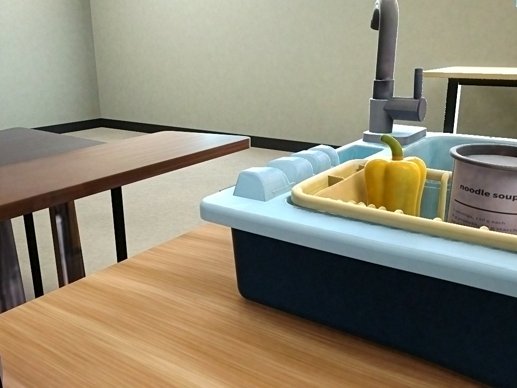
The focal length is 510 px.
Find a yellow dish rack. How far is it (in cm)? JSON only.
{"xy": [345, 182], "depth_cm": 38.6}
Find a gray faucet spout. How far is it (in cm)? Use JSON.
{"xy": [387, 21], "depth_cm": 53.7}
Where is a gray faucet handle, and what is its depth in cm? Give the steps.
Pixel: (419, 75)
Opposite edges: (416, 68), (422, 120)
Apparent span = √((422 - 416)² + (120 - 68)²) = 52 px
True span ≈ 5.6 cm
Distance from the camera = focal length × true span / apparent span = 510 × 5.6 / 52 = 54.9 cm
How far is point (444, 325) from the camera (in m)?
0.300
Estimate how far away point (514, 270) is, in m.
0.250
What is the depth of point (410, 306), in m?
0.310
